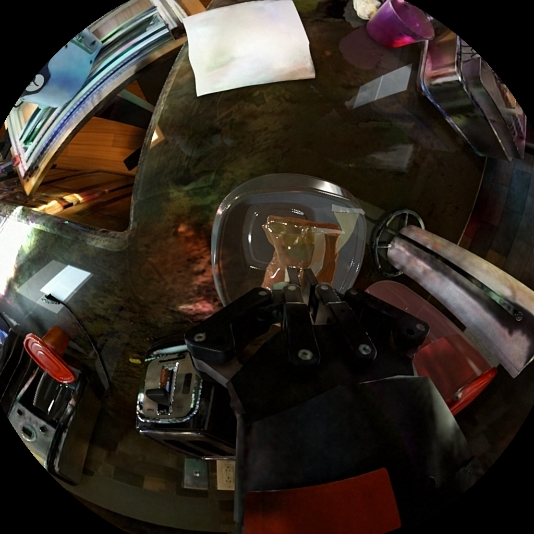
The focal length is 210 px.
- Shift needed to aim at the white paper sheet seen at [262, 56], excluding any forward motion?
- The move is 3 cm left and 25 cm up.
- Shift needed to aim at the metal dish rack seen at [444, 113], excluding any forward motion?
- The move is 26 cm right and 23 cm up.
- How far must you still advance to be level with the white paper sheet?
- Roughly 11 cm ahead of the tips.
